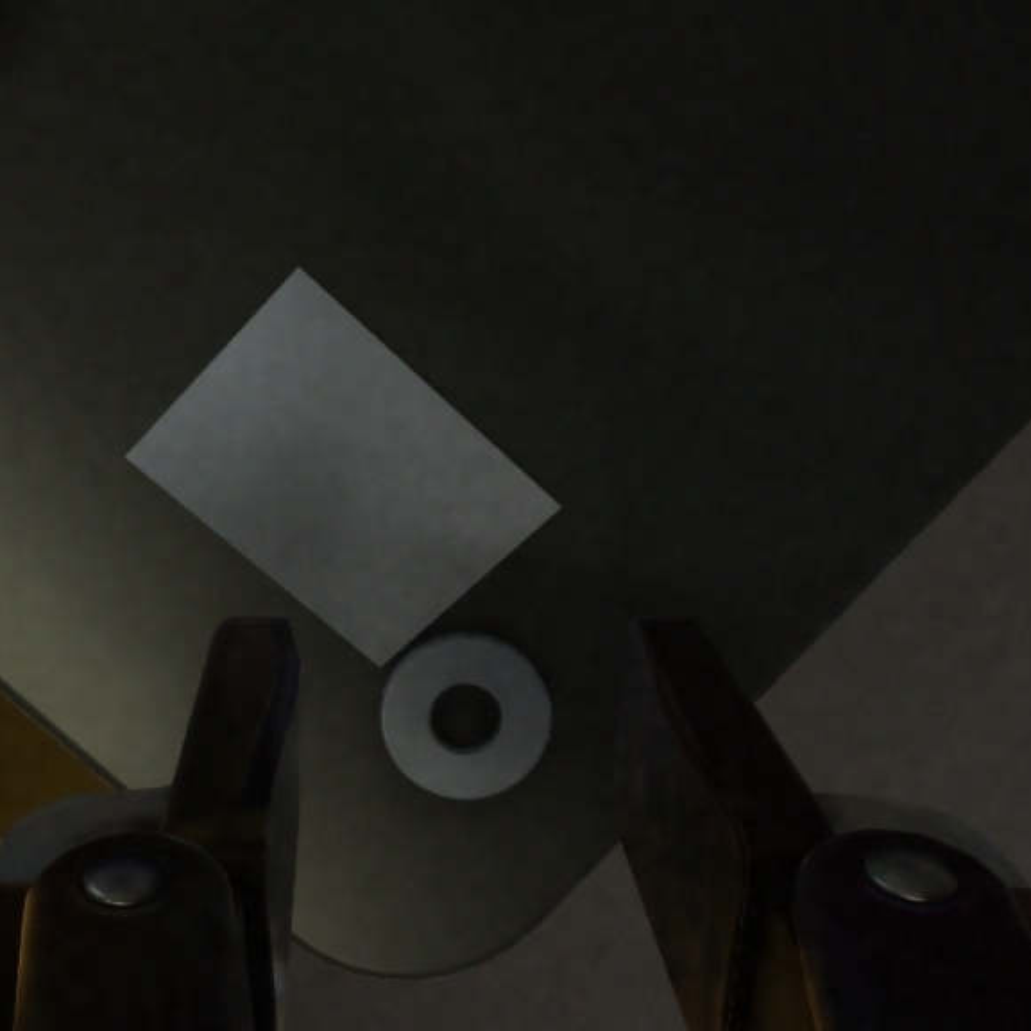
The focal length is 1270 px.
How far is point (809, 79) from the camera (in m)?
0.140
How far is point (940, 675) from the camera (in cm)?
119.1
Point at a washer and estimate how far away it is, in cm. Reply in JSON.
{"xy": [487, 772], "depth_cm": 14.7}
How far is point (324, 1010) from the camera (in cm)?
123.4
